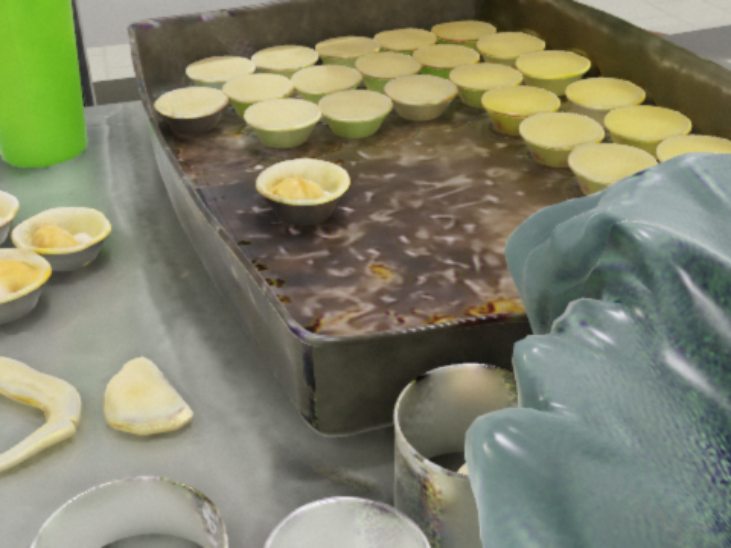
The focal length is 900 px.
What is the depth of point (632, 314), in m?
0.24
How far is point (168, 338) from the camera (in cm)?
43.7
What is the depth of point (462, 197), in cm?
53.8
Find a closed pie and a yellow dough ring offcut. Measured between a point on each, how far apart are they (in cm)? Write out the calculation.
Closed pie: pixel (351, 119), depth: about 59.4 cm
Yellow dough ring offcut: pixel (40, 395), depth: about 39.3 cm
Offset across the image: about 21.5 cm
Depth offset = 59.4 - 39.3 = 20.1 cm
Distance = sqrt(offset across the image^2 + depth offset^2) = sqrt(21.5^2 + 20.1^2) = 29.4 cm
